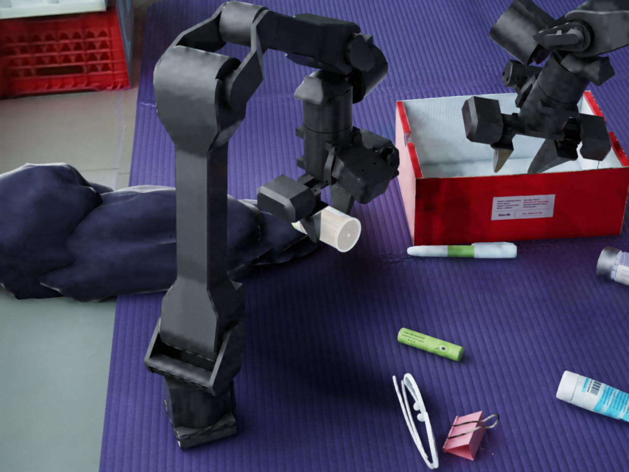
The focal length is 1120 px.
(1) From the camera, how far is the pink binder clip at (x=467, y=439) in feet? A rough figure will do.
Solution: About 4 ft.
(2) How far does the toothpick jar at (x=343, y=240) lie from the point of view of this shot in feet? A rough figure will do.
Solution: About 4 ft.
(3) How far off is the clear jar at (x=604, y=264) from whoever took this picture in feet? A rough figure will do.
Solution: 4 ft, roughly.
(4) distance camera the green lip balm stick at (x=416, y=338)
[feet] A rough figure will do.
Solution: Somewhere near 4 ft.
